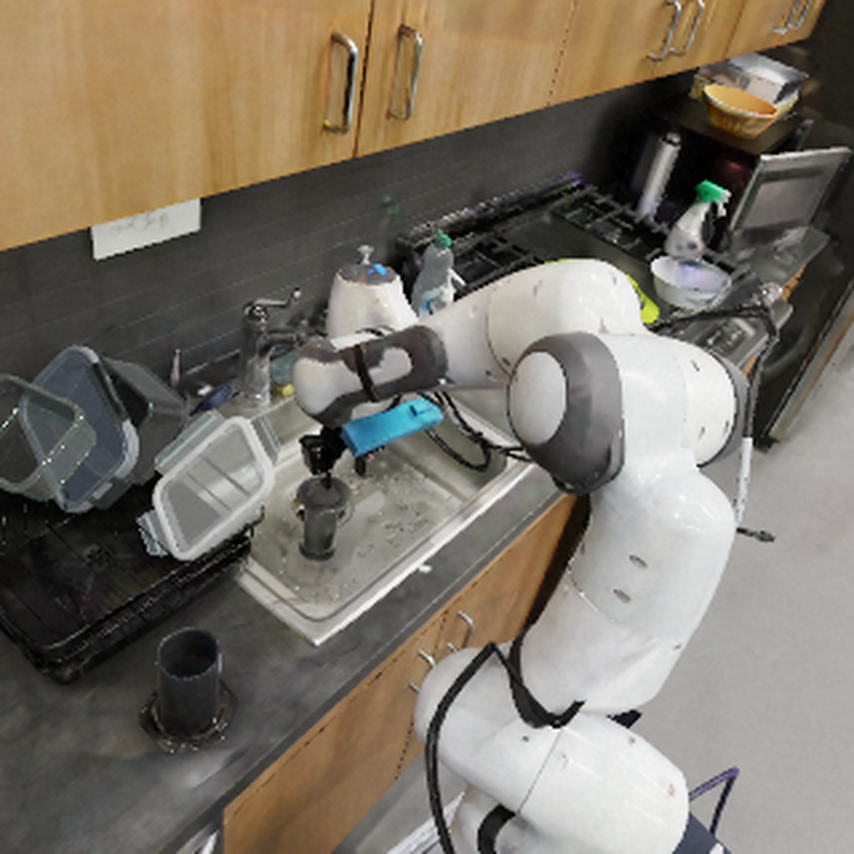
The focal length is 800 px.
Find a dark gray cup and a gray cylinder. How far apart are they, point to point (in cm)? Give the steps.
Dark gray cup: at (188, 665), depth: about 91.4 cm
Gray cylinder: at (318, 513), depth: about 121.3 cm
Gap across the image: about 16.4 cm
Depth gap = 121.3 - 91.4 = 29.9 cm
Total distance = sqrt(gap across the image^2 + depth gap^2) = sqrt(16.4^2 + 29.9^2) = 34.1 cm
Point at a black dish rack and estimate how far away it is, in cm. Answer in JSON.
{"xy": [49, 612], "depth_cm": 96.2}
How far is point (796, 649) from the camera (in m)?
2.374
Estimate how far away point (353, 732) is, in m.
1.243
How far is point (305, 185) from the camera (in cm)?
138.8
